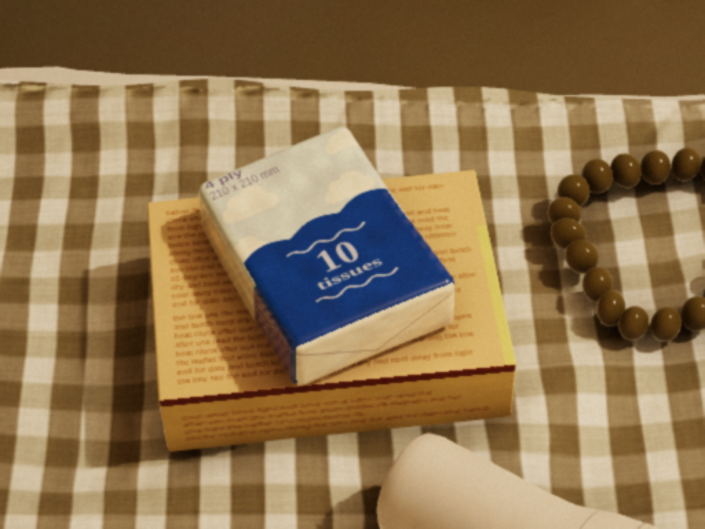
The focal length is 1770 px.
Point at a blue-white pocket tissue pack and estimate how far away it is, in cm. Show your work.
Position in the image: (303, 205)
Opposite edges: (242, 300), (403, 211)
Size in pixels = √((403 − 242)² + (300 − 211)²) = 184 px
Physical size ≈ 5.5 cm
Distance = focal length × physical size / size in pixels = 1770 × 5.5 / 184 = 52.9 cm
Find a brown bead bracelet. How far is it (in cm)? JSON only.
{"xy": [653, 170], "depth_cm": 58.6}
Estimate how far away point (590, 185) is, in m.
0.587
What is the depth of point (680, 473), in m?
0.525
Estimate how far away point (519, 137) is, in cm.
61.2
